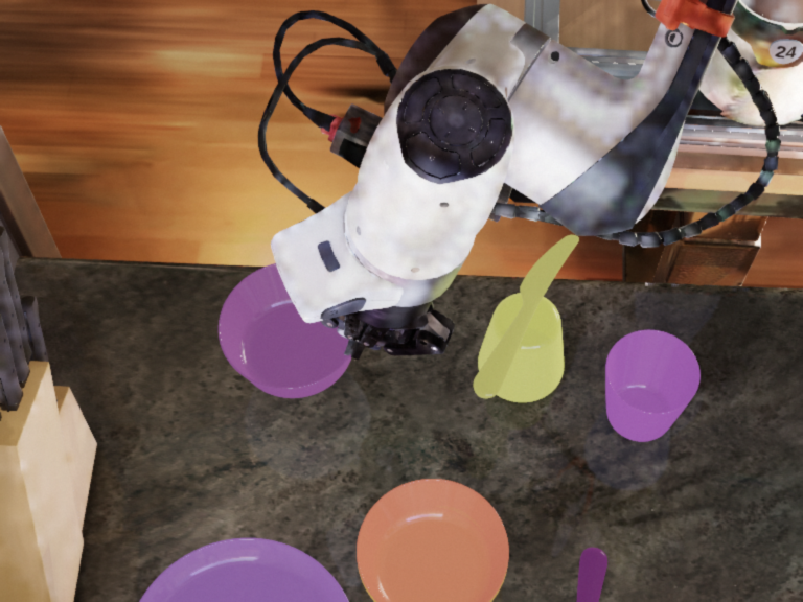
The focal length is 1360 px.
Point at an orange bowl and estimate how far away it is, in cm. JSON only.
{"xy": [445, 562], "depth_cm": 111.1}
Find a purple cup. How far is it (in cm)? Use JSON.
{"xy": [643, 373], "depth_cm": 118.0}
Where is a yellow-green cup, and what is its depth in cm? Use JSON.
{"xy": [545, 354], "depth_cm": 113.5}
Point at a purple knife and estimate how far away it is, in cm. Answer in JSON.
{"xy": [589, 571], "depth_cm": 110.9}
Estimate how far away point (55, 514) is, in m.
1.04
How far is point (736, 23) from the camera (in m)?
1.33
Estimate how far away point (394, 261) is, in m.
0.88
